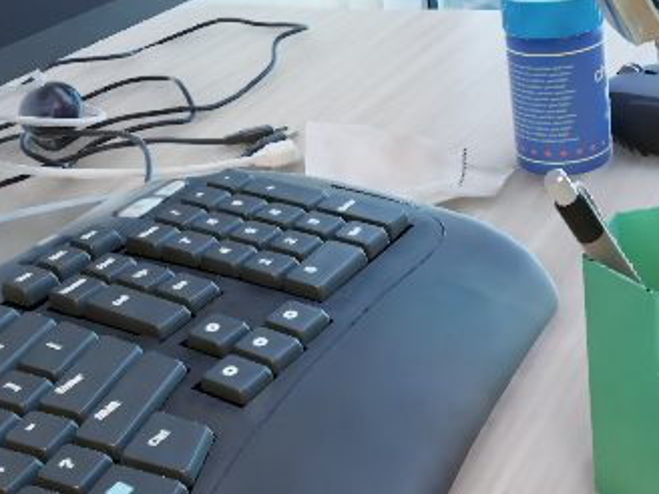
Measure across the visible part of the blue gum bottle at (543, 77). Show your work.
Real size ≈ 5.0 cm
Edges: (508, 81), (606, 71)
Size in pixels = √((606 − 508)² + (81 − 71)²) = 99 px
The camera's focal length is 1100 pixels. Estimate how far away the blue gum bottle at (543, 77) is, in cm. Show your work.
Distance = focal length × real size ÷ size in pixels = 1100 × 5.0 ÷ 99 = 55.6 cm
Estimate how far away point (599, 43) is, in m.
0.56
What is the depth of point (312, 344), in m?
0.40
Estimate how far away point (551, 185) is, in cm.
30.1
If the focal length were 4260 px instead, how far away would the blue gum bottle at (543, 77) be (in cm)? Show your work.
Distance = focal length × real size ÷ size in pixels = 4260 × 5.0 ÷ 99 = 215.2 cm
